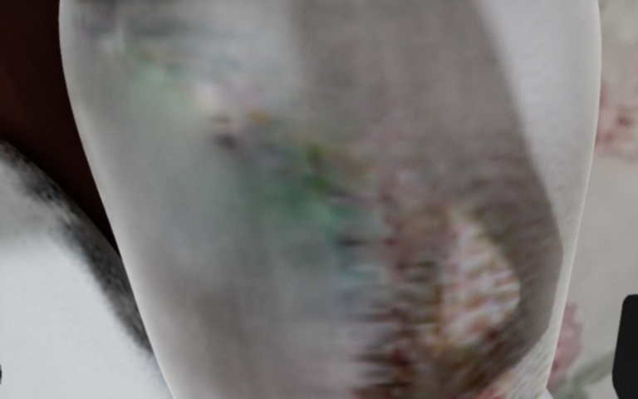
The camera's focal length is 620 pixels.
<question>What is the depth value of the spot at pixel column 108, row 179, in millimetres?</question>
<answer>94 millimeters</answer>
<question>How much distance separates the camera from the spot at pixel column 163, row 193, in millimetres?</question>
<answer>84 millimeters</answer>
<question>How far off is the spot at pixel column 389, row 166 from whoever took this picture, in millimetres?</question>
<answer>76 millimeters</answer>
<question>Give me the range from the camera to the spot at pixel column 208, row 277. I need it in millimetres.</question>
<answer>88 millimeters</answer>
